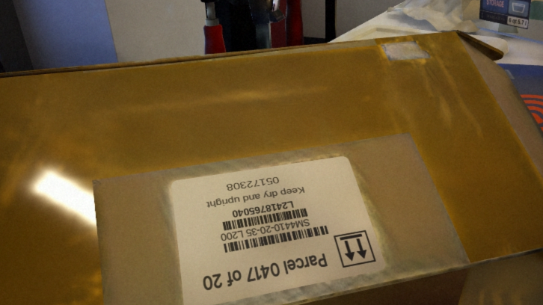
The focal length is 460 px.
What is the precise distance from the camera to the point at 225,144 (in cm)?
19.0

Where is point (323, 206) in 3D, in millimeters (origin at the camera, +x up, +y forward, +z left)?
(-22, 181, -21)

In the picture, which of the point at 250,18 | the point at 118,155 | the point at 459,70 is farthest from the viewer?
the point at 250,18

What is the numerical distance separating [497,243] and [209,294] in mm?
115

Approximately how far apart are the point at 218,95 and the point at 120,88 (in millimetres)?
42

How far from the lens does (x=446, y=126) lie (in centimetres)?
21.0

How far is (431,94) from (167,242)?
140 millimetres

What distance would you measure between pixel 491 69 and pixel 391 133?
86mm

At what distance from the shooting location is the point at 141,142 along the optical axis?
18.6 cm

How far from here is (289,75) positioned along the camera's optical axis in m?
0.214

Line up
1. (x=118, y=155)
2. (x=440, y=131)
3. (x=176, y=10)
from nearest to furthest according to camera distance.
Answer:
(x=118, y=155) < (x=440, y=131) < (x=176, y=10)

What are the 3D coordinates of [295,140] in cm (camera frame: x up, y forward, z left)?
(0.5, 19.6, -1.0)

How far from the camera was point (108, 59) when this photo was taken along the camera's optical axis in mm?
1655

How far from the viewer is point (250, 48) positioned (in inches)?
27.53

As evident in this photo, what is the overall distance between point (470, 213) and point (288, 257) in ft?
0.261

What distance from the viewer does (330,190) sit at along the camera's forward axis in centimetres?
18.5

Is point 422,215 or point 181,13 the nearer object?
point 422,215

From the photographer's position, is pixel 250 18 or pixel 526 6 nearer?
pixel 526 6

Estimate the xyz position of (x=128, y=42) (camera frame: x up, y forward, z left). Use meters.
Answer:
(0.400, 1.660, 0.523)

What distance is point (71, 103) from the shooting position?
19.2cm

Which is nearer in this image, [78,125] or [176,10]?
[78,125]

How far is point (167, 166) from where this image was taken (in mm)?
182
